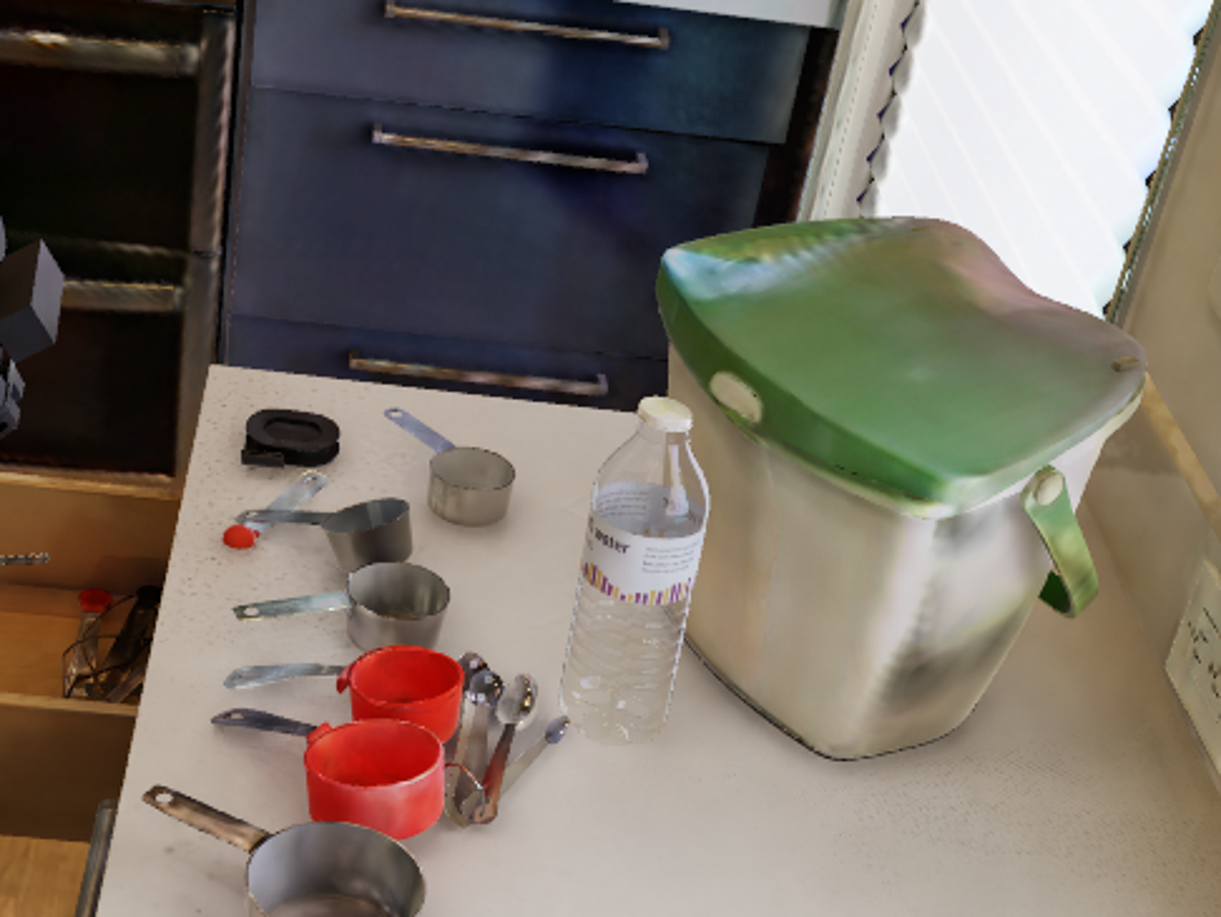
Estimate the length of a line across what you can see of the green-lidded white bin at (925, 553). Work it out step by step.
Physical size: about 31.4 cm
Edge pixels: (892, 216), (935, 740)
Size in pixels = sqrt((935 - 892)^2 + (740 - 216)^2) = 526 px
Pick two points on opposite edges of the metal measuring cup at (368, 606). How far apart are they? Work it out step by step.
Physical size: about 13.1 cm
Edge pixels: (233, 613), (447, 603)
Size in pixels = sqrt((447 - 233)^2 + (613 - 603)^2) = 214 px
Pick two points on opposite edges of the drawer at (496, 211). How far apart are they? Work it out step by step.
Physical size: about 30.0 cm
Edge pixels: (482, 338), (508, 113)
Size in pixels = sqrt((508 - 482)^2 + (338 - 113)^2) = 226 px
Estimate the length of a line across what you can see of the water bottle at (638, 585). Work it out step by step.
Physical size: about 6.2 cm
Edge pixels: (578, 575), (690, 594)
Size in pixels = sqrt((690 - 578)^2 + (594 - 575)^2) = 114 px
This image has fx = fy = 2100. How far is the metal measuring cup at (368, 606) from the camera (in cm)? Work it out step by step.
Distance = focal length * physical size / size in pixels = 2100 * 13.1 / 214 = 128.6 cm
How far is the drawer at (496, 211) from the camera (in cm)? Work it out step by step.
Distance = focal length * physical size / size in pixels = 2100 * 30.0 / 226 = 278.8 cm
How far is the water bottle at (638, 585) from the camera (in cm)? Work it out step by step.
Distance = focal length * physical size / size in pixels = 2100 * 6.2 / 114 = 114.2 cm
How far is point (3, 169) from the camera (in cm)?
248.5
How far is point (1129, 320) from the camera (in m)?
1.496
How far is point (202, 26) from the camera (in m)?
2.397
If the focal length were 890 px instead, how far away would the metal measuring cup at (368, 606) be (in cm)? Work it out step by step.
Distance = focal length * physical size / size in pixels = 890 * 13.1 / 214 = 54.5 cm
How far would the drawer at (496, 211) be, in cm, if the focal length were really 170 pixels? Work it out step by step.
Distance = focal length * physical size / size in pixels = 170 * 30.0 / 226 = 22.6 cm
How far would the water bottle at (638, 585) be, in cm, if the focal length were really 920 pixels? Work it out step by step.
Distance = focal length * physical size / size in pixels = 920 * 6.2 / 114 = 50.0 cm
